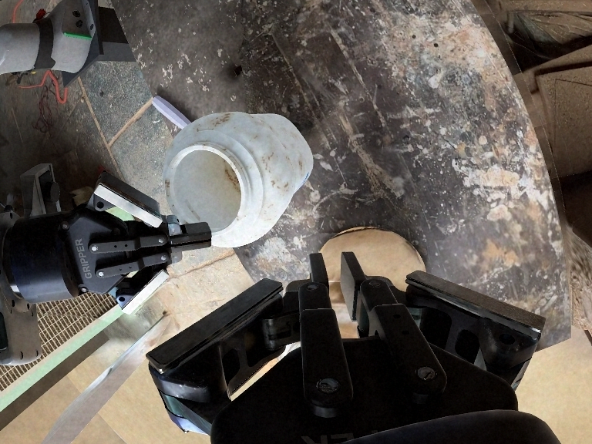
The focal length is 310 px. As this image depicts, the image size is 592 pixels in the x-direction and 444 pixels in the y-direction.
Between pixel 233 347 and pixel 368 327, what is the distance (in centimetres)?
5.8

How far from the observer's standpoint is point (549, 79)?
48.4 cm

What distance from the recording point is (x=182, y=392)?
2.86 inches

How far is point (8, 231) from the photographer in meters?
0.171

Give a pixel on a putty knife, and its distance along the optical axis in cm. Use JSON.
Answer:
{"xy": [167, 112], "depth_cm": 47.9}

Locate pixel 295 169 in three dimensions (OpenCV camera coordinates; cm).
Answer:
(0.0, -5.3, 30.3)

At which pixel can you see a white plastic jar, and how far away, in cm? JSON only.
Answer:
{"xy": [236, 179], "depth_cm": 43.2}

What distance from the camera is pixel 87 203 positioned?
20.3 cm

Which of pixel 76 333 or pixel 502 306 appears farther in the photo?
pixel 76 333

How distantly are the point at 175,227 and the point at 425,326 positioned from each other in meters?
0.203

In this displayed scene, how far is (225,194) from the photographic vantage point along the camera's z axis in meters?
0.398

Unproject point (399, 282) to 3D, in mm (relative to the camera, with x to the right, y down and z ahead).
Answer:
(117, 68, 328)

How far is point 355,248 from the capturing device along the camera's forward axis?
38.5cm

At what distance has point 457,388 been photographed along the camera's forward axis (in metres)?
0.066

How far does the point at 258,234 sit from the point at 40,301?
0.682 feet

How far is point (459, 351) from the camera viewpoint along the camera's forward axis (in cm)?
10.1

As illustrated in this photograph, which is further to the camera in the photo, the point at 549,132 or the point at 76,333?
the point at 76,333

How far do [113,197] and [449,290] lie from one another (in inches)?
8.66

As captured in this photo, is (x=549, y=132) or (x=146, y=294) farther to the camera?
(x=549, y=132)
